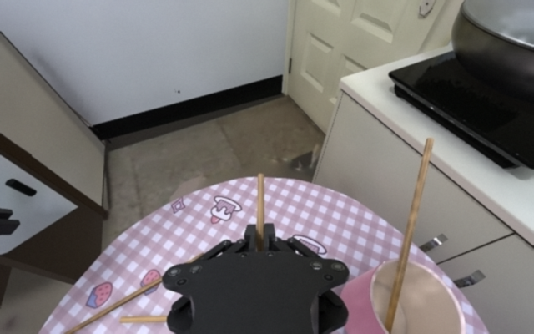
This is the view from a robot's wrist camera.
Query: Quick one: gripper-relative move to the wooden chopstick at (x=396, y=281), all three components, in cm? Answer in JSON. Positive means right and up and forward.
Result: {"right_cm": 14.3, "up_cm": -7.6, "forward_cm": 4.2}
